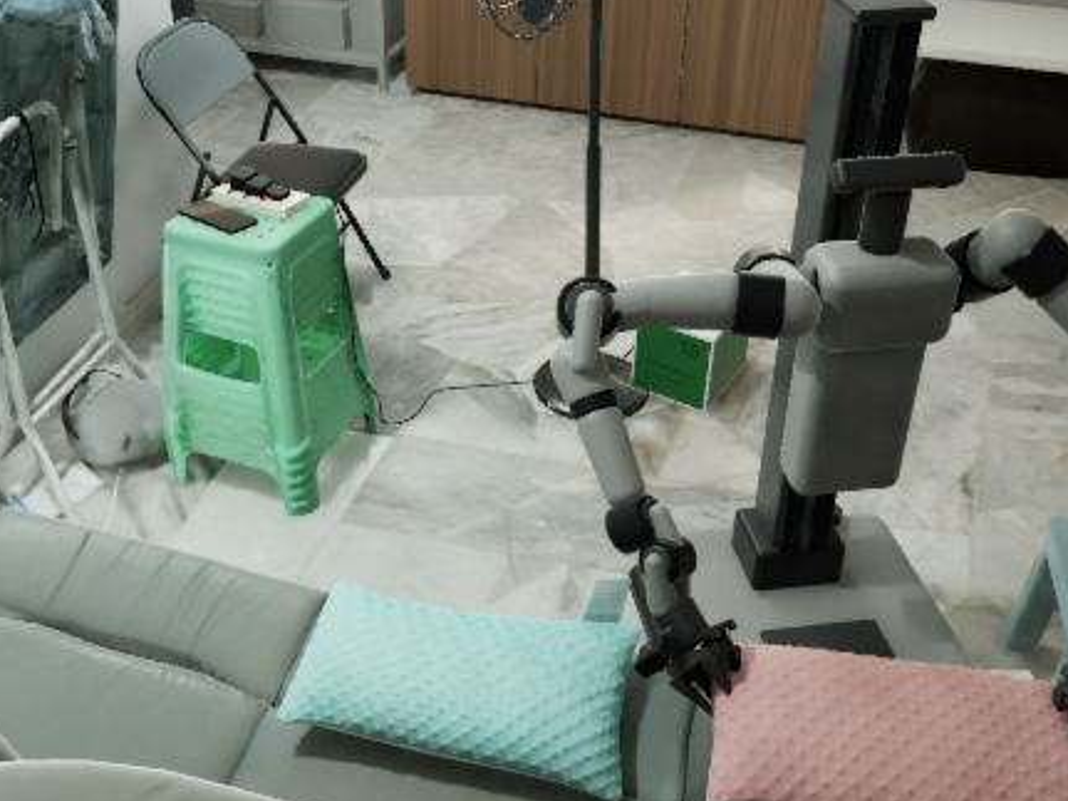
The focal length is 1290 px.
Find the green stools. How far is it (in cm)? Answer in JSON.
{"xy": [234, 296], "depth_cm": 253.9}
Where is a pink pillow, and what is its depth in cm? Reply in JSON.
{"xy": [851, 747], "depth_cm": 145.9}
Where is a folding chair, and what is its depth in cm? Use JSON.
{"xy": [325, 177], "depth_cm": 322.6}
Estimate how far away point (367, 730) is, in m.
1.62
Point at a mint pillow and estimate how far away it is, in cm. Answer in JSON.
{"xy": [546, 708], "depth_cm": 161.0}
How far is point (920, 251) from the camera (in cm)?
179.3
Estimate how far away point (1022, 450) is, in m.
2.89
